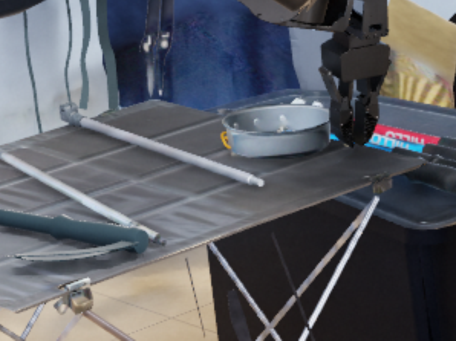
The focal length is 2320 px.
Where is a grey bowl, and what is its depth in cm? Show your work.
Pixel: (254, 124)
Endpoints: (226, 131), (330, 131)
Size in the image = 330 - 226 = 104 px
Physical size ≈ 14.7 cm
Distance = focal length × physical size / size in the image = 2320 × 14.7 / 104 = 327.9 cm
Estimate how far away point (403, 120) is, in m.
3.746
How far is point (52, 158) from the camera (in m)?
3.330
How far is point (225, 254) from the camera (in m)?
3.750
